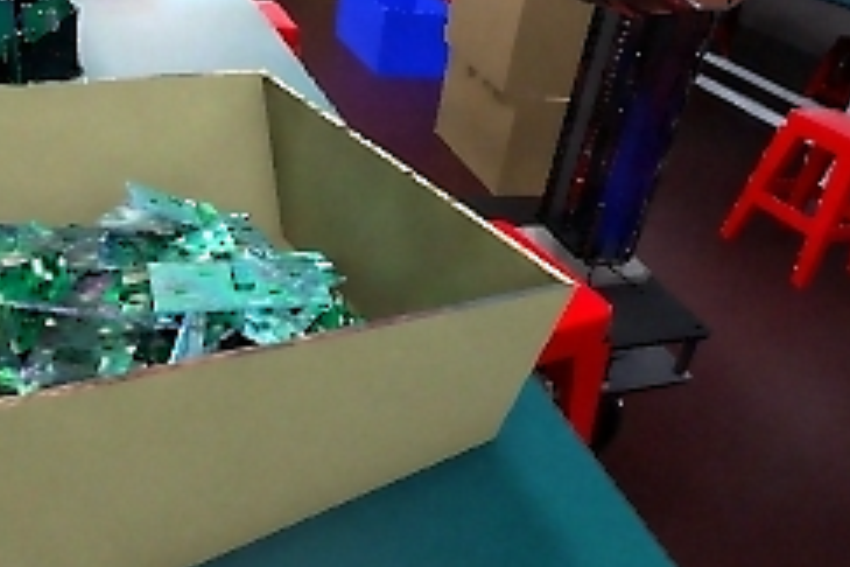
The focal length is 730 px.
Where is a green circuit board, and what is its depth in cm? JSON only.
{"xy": [267, 285], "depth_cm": 25.3}
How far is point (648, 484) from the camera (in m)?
1.376
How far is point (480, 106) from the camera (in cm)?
240.7
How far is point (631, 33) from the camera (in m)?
1.062
